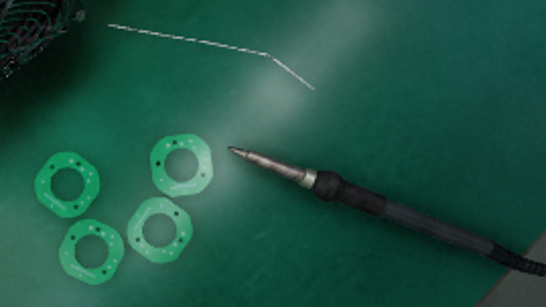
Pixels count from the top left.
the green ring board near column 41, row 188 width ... 4.1 cm
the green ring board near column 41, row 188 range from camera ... 24.6 cm
